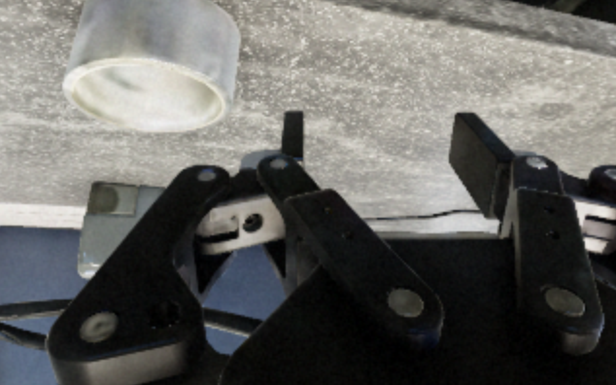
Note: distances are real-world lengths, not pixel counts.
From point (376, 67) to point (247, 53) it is 0.089m.
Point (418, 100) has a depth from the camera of 0.344m.
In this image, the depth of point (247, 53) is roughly 0.280m.
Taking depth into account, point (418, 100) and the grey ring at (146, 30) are 0.216m apart.
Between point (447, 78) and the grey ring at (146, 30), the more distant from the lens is point (447, 78).
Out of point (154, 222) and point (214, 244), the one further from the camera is point (214, 244).
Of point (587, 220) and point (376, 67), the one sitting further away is point (376, 67).
